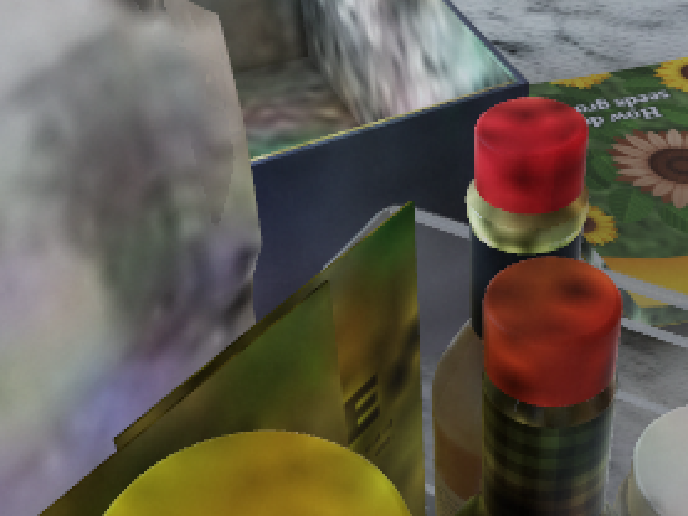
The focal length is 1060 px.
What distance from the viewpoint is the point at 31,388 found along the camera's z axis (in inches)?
8.34

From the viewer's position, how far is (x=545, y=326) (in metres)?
0.179

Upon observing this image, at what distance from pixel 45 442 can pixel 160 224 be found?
53mm

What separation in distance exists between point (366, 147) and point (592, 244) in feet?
0.452

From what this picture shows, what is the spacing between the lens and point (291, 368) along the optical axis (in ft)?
0.790

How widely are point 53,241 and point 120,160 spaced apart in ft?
0.076

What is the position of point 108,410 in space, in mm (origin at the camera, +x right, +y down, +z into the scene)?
(-52, 34, 235)

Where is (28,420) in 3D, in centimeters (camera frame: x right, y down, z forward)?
(-6.4, 3.3, 21.4)

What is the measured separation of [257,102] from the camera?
60.2 cm

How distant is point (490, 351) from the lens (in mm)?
186

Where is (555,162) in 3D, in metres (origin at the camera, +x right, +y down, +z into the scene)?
(0.044, -0.019, 0.222)

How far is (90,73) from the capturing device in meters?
0.209

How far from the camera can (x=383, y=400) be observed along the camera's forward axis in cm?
29.2

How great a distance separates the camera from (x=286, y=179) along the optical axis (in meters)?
0.359

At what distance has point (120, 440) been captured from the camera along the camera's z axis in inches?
8.02
